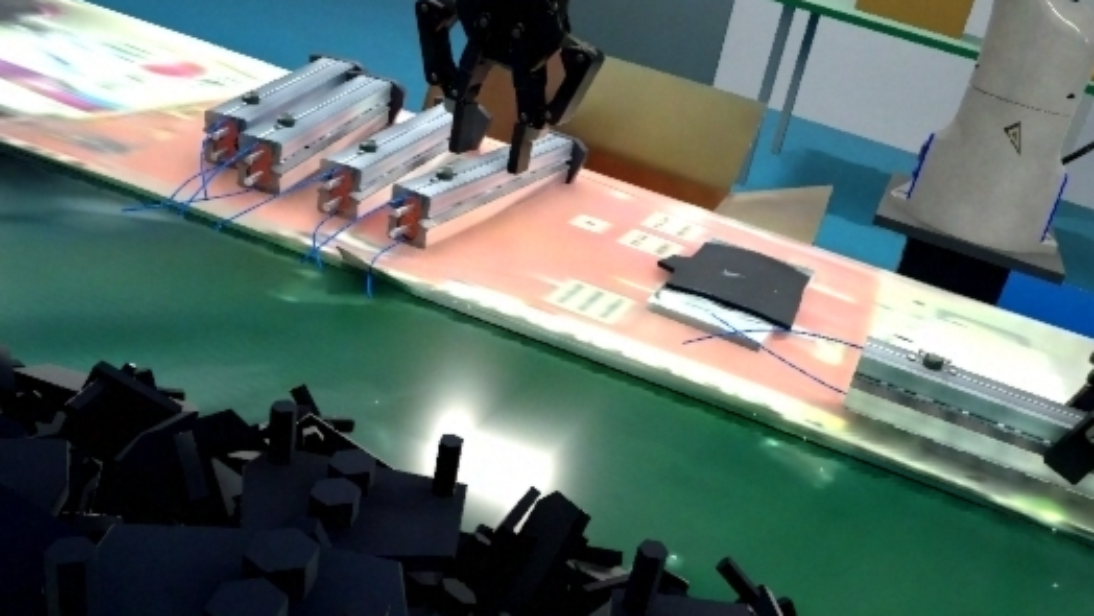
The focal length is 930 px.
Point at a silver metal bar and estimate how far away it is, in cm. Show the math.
Pixel: (445, 207)
Endpoints: (432, 171), (455, 234)
Size in the image = √((455 − 432)² + (234 − 171)²) = 67 px
Actual size ≈ 4.5 cm
Depth = focal length × actual size / size in the image = 930 × 4.5 / 67 = 62.5 cm
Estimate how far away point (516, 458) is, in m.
0.445
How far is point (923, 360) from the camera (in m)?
0.529
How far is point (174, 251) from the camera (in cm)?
54.2
